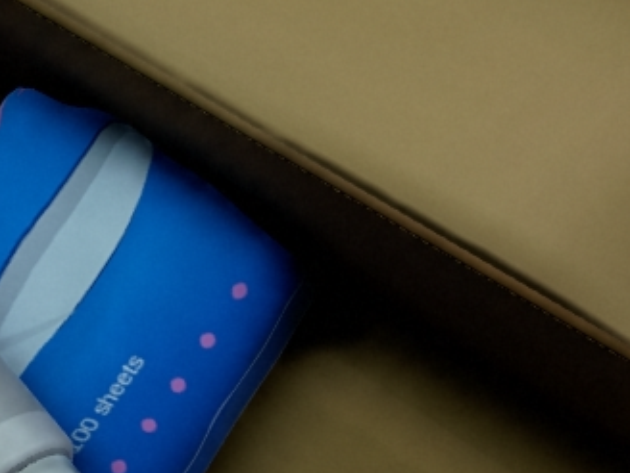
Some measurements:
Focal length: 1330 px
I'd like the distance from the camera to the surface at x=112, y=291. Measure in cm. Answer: about 31.5 centimetres
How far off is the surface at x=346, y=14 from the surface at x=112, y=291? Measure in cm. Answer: about 8.4 centimetres
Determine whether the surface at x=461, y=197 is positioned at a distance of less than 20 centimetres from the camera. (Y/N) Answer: N
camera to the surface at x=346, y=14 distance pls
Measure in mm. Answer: about 300 millimetres
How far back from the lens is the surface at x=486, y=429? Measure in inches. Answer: about 12.7 inches
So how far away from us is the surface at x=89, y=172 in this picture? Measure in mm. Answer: about 330 millimetres
